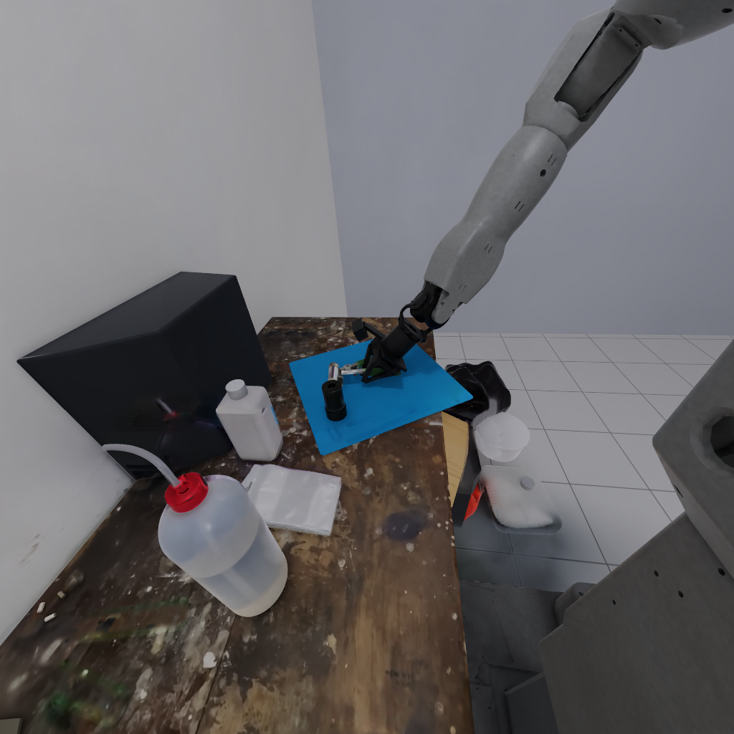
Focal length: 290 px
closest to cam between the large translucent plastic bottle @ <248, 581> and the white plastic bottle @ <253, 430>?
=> The large translucent plastic bottle
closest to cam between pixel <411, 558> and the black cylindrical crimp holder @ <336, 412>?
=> Pixel <411, 558>
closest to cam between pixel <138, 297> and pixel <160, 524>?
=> Pixel <160, 524>
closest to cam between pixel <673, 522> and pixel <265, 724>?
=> Pixel <673, 522>
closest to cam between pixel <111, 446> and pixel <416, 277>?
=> Pixel <111, 446>
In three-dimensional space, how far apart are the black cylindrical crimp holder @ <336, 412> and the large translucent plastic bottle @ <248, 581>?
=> 0.319 m
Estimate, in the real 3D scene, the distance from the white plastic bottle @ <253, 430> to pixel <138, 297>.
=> 0.306 m
